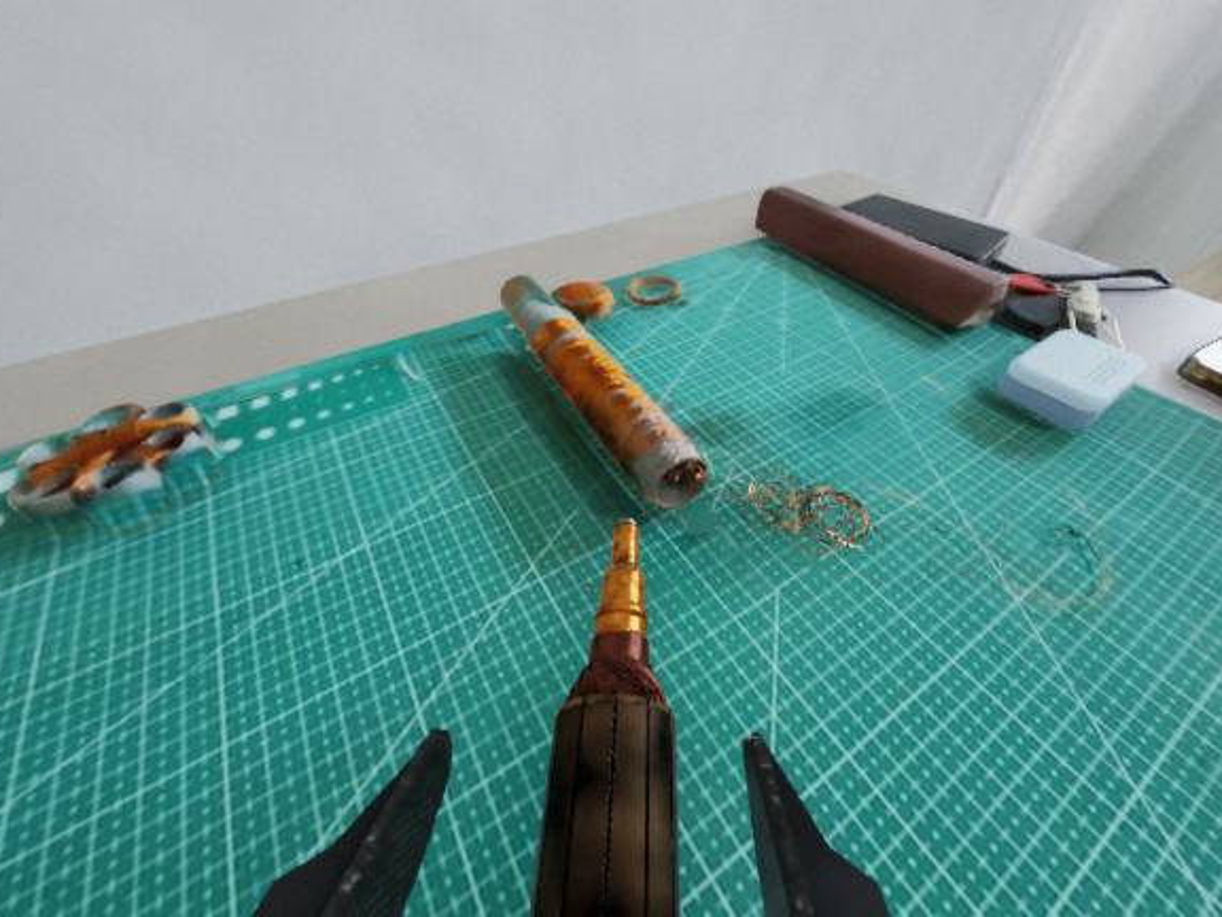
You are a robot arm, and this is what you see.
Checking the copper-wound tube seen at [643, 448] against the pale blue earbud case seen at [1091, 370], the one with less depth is the copper-wound tube.
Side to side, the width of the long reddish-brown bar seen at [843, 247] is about 4 cm.
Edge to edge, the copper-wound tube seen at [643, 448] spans 3 cm.
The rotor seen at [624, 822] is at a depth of 11 cm.
